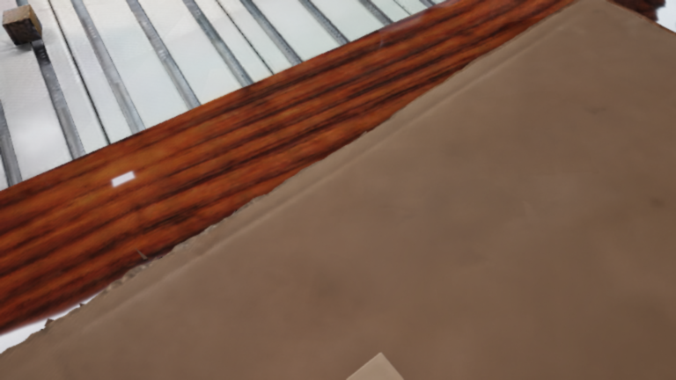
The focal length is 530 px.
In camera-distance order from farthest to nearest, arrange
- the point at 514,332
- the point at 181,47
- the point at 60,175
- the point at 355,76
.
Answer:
the point at 181,47, the point at 355,76, the point at 60,175, the point at 514,332

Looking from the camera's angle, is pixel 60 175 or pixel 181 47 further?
pixel 181 47

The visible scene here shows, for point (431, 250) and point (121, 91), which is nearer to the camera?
point (431, 250)

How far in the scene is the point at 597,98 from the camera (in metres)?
0.334

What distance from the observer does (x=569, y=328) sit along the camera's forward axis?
24.7 centimetres

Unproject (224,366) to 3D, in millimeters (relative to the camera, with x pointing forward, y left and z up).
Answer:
(245, 53, -82)

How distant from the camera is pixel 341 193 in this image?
11.88 inches

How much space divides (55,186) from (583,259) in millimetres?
305

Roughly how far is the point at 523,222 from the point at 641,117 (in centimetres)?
11.4

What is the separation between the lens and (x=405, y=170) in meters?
0.307

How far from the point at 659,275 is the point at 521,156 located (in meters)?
0.094

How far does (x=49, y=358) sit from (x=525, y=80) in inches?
12.46

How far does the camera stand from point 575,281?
260 mm

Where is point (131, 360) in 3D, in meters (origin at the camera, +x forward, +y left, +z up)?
(0.249, 0.097, -0.080)

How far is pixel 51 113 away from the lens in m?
0.365

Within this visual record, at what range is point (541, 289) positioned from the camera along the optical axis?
0.847ft

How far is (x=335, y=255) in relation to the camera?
0.276m
